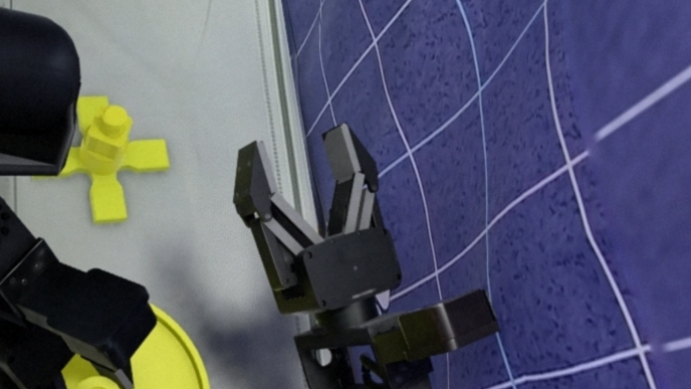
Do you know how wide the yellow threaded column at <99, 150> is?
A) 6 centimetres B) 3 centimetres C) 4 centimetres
C) 4 centimetres
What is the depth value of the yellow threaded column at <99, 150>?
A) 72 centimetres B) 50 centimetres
A) 72 centimetres
